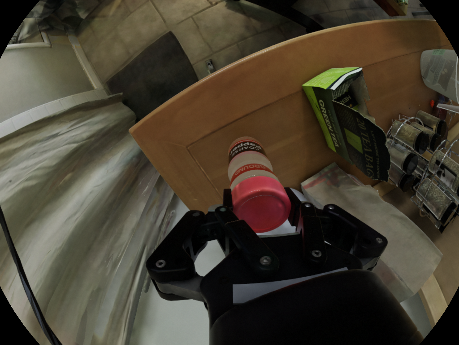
lateral correction for the wire spice rack at column 421, row 179 (m): right by 0.32
fingertips → the spice jar at column 413, row 140 (m): 0.34
gripper advance to level with the green black box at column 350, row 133 (m): 0.03
the green black box in-plane TCP correction (m): right by 0.13 / up by 0.07
the wire spice rack at column 421, row 179 camera distance (m): 0.18
